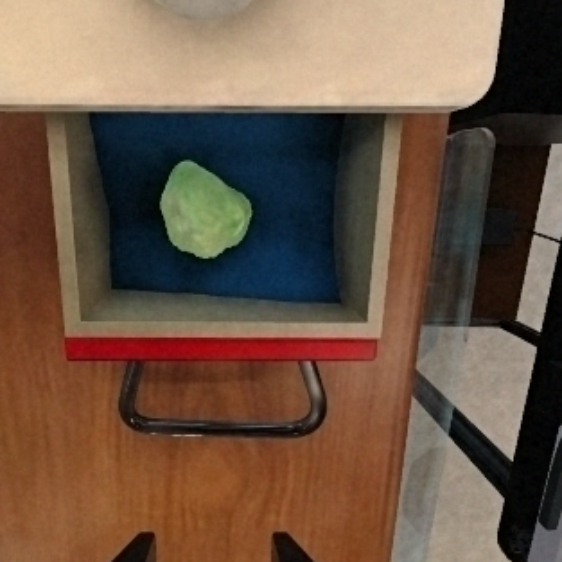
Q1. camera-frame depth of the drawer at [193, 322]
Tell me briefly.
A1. Estimated at 6 inches.

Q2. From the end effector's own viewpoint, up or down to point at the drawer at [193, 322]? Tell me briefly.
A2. Shift up, then it points at the drawer at [193, 322].

